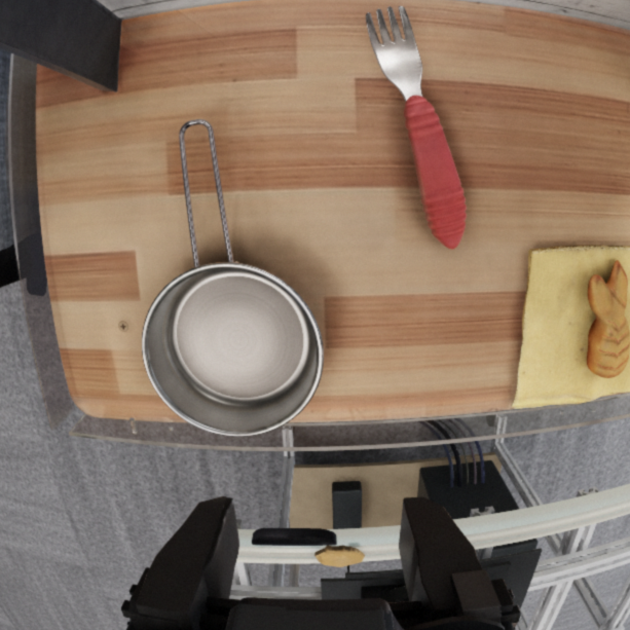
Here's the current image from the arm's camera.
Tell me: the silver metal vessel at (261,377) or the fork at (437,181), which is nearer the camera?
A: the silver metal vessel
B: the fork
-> B
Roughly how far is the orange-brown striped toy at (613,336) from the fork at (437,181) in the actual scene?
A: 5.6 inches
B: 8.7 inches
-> A
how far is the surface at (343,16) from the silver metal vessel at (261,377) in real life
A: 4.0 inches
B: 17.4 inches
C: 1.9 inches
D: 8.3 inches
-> D
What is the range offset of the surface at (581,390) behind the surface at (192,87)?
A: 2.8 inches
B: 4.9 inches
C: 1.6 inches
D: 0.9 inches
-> C
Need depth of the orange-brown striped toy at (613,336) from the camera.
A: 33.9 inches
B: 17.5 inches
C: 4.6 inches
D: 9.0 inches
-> D
